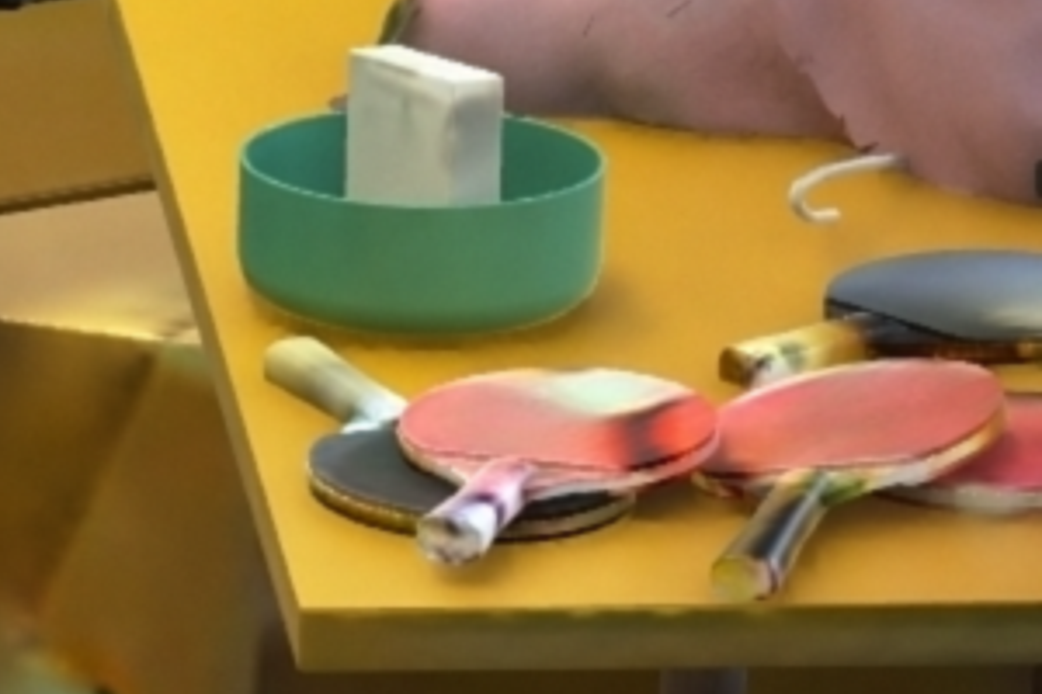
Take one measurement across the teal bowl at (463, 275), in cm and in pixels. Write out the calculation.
Physical size: about 17.3 cm
Edges: (236, 221), (603, 228)
Size in the image = sqrt((603 - 236)^2 + (228 - 221)^2) = 367 px
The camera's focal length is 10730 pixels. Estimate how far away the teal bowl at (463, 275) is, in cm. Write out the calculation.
Depth = focal length * physical size / size in the image = 10730 * 17.3 / 367 = 505.8 cm
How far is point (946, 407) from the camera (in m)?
4.82
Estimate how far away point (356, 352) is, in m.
5.02
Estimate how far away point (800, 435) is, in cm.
482.6
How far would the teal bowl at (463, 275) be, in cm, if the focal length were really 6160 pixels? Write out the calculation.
Depth = focal length * physical size / size in the image = 6160 * 17.3 / 367 = 290.4 cm
